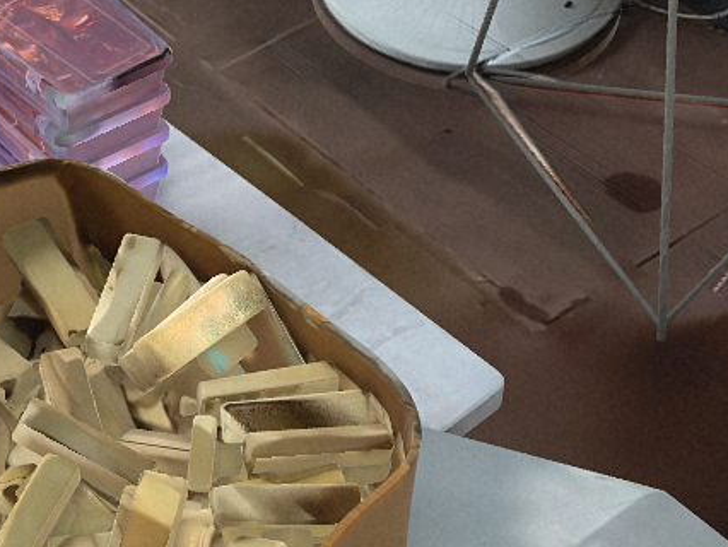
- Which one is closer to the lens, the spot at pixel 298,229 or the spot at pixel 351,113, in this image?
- the spot at pixel 298,229
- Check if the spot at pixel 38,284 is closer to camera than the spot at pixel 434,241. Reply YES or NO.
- YES
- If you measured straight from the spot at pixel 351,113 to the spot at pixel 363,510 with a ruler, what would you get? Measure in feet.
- around 5.6 feet
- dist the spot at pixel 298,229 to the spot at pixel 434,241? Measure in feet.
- around 3.4 feet
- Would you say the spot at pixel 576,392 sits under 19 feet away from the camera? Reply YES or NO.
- YES
